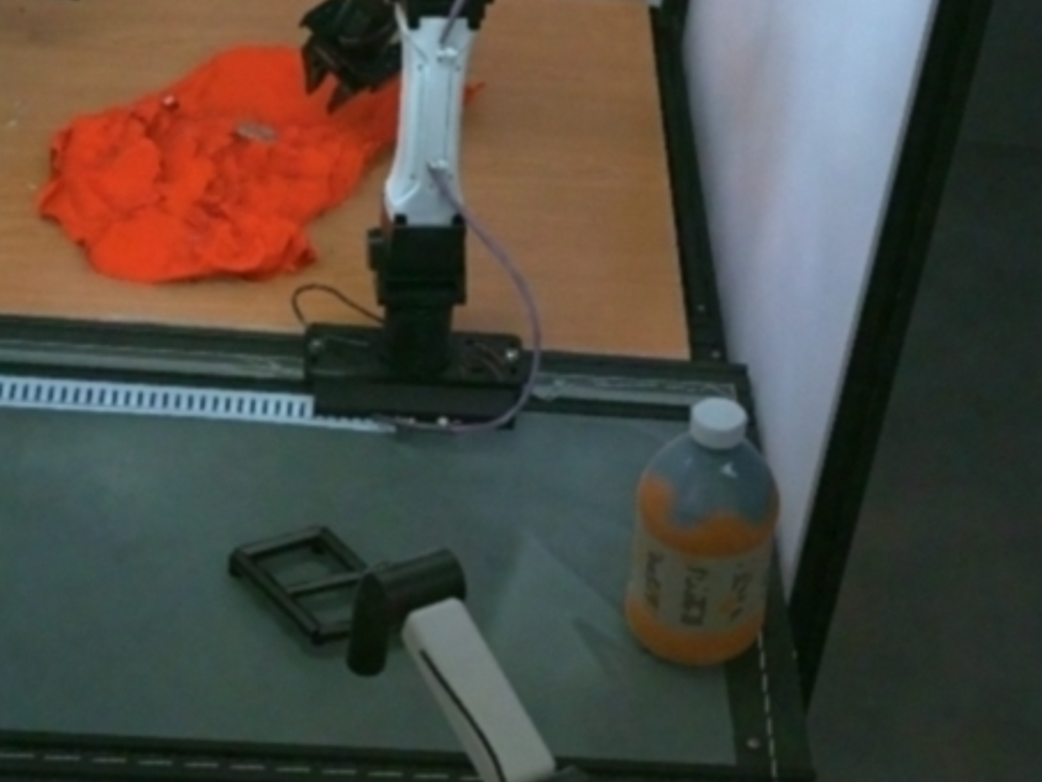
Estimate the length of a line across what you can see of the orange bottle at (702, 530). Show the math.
Real span ≈ 10.7 cm
Edge pixels: (637, 524), (772, 538)
Span in pixels = √((772 - 637)² + (538 - 524)²) = 136 px
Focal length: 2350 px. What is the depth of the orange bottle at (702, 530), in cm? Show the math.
Depth = focal length · real span / span in pixels = 2350 · 10.7 / 136 = 184.9 cm
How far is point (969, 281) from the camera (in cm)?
375.8
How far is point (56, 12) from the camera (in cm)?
258.4
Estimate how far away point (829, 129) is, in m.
1.974
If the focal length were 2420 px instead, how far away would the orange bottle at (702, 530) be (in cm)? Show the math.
Depth = focal length · real span / span in pixels = 2420 · 10.7 / 136 = 190.4 cm
